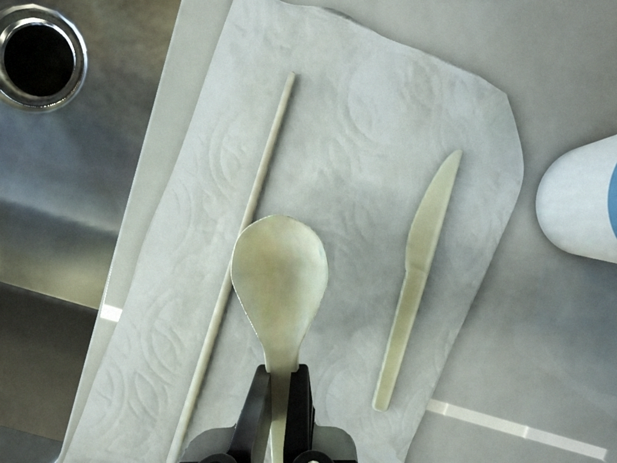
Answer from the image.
[request] Tell me how far it is between the beige spoon at <264, 270> and the thin beige rod at <209, 346>.
[reply] 6.6 centimeters.
[request] Which is more close to camera, the beige spoon at <264, 270> or the thin beige rod at <209, 346>?
[reply] The beige spoon.
[request] Find the real distance, not the image one, between pixel <196, 322> and pixel <599, 445>.
[reply] 24.8 centimeters.
[request] Depth to pixel <591, 347>, please.
[reply] 13.5 centimeters.
[request] Please report the distance between the lens and pixel <67, 257>.
[reply] 29.4 centimeters.
[request] Pixel <135, 293> is how far from the camera?
[reply] 12.6 centimeters.
[request] Order pixel <42, 404> and pixel <372, 188> by distance to the camera: which is closest?
[reply] Pixel <372, 188>.
